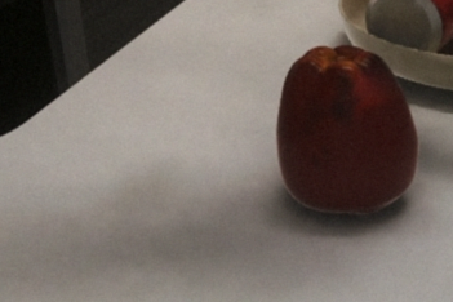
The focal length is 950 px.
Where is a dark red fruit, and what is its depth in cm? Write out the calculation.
Pixel: (333, 127)
Edge pixels: (347, 45), (347, 212)
Apparent size = 212 - 45 = 167 px
True size ≈ 8.5 cm
Distance = focal length · true size / apparent size = 950 · 8.5 / 167 = 48.4 cm
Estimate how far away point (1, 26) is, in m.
0.930
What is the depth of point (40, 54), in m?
0.996
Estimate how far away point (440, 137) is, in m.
0.565
